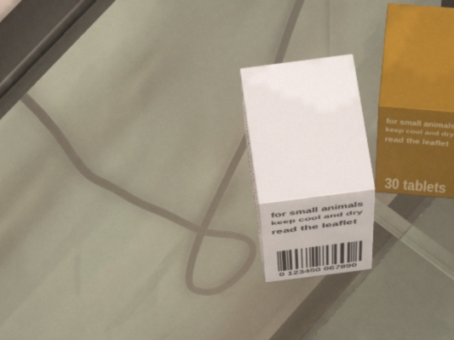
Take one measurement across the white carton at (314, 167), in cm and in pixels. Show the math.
Actual size ≈ 6.2 cm
Opposite edges: (250, 176), (370, 160)
Apparent size = sqrt((370 - 250)^2 + (176 - 160)^2) = 121 px
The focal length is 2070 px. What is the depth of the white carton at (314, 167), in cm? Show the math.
Distance = focal length * actual size / apparent size = 2070 * 6.2 / 121 = 106.1 cm
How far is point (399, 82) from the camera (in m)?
1.079
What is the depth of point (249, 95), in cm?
108.2
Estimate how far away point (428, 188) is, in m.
1.160
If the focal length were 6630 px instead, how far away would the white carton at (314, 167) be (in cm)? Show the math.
Distance = focal length * actual size / apparent size = 6630 * 6.2 / 121 = 339.7 cm
